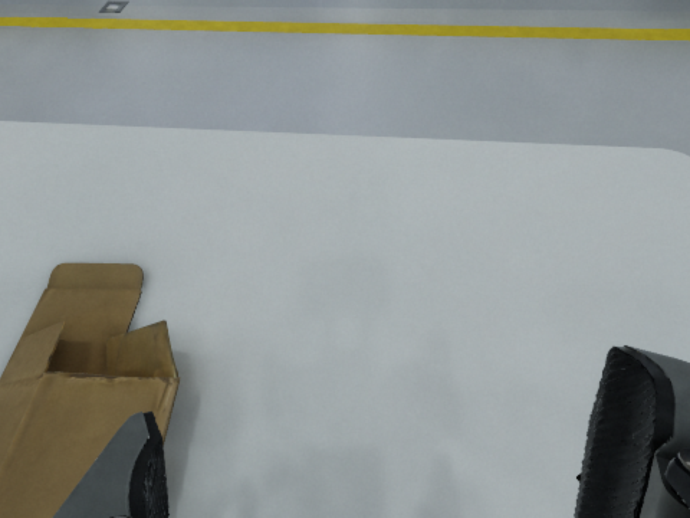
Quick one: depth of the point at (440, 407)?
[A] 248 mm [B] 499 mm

[A]

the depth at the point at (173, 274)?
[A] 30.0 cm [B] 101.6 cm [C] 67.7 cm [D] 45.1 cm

[A]

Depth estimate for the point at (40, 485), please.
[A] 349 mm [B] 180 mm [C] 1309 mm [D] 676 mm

[B]

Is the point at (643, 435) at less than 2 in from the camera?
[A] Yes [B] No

[B]

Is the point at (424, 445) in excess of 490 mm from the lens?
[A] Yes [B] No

[B]

